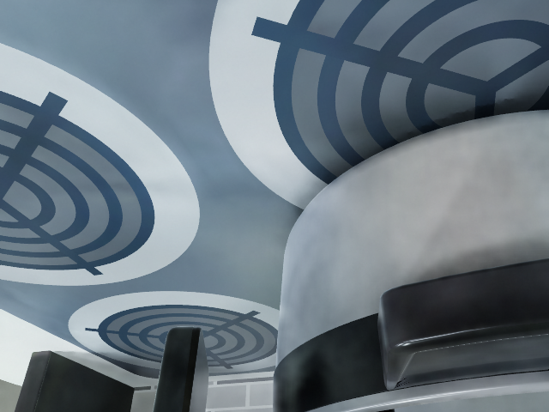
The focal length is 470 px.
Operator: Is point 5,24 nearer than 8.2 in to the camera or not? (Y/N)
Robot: Y
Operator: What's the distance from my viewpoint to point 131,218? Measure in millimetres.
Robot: I'd estimate 143 mm.
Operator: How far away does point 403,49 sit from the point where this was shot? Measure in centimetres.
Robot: I'd say 9.2 cm.
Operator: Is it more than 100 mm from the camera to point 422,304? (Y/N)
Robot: N
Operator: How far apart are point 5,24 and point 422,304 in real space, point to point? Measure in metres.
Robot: ~0.089 m
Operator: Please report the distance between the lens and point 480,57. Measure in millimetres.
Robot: Somewhere near 93 mm.
